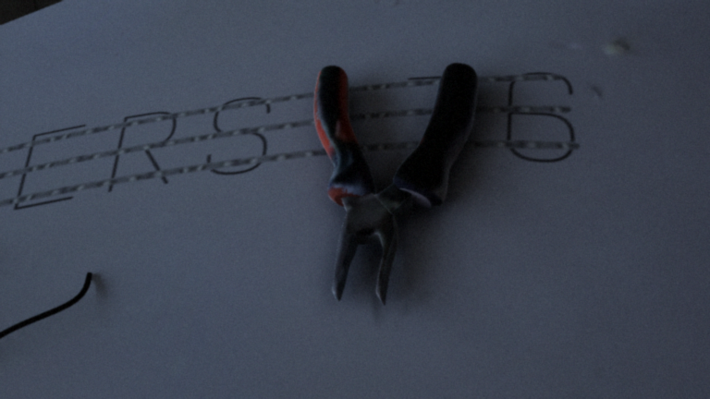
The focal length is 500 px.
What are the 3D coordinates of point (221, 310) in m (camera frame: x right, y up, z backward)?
(-0.071, -0.059, -0.266)

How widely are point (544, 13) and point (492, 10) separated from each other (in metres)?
0.038

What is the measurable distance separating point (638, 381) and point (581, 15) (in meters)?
0.257

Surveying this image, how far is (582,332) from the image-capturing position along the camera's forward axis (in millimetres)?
238

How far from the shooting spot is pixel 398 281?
263 mm

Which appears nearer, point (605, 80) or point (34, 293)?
point (34, 293)

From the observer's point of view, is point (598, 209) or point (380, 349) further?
point (598, 209)

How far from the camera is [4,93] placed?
16.58 inches

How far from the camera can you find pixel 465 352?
0.239m

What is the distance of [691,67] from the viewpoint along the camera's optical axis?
316 millimetres

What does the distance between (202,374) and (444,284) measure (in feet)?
0.424

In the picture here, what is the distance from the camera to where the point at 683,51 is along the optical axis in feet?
1.064

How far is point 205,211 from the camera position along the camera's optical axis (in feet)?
1.001

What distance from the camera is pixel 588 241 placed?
10.30 inches

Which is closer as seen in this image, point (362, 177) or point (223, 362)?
point (223, 362)

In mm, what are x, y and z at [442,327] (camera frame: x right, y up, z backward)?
(43, -63, -247)

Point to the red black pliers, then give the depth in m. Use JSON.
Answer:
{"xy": [371, 216], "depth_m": 0.266}

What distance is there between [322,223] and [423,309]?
7.7cm
